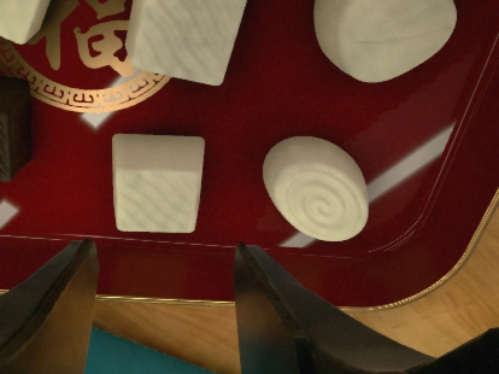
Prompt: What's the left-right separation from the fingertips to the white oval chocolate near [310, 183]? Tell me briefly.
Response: Around 41 mm right.

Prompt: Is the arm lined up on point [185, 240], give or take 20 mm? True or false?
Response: false

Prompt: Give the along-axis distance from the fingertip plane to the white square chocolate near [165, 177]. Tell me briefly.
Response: About 20 mm.

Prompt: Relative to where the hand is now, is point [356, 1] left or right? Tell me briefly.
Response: Pretty sure it's right.

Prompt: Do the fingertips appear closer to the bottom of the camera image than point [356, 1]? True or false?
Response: True.

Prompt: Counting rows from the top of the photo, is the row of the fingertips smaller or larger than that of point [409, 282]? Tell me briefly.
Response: The row number is smaller for the fingertips.

